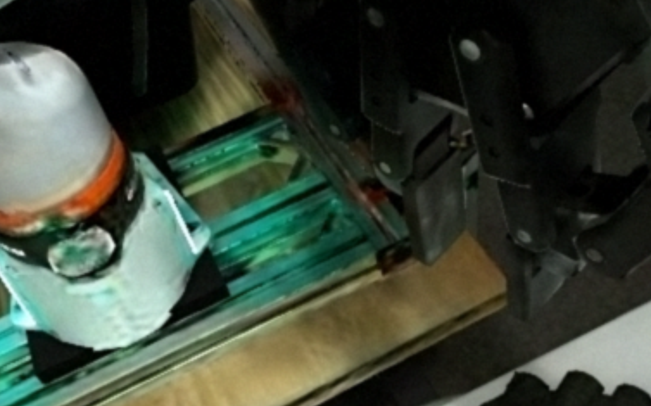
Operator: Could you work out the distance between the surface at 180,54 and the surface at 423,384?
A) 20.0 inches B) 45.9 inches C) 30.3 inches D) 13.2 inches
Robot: C
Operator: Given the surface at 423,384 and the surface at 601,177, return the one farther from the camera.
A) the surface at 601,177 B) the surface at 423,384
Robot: B
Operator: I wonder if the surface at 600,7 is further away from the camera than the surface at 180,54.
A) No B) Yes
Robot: A
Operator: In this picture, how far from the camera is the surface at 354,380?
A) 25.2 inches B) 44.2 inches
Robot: A
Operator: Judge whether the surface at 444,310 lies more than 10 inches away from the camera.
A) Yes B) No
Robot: A
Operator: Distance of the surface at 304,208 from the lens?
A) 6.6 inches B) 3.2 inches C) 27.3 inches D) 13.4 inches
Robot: C
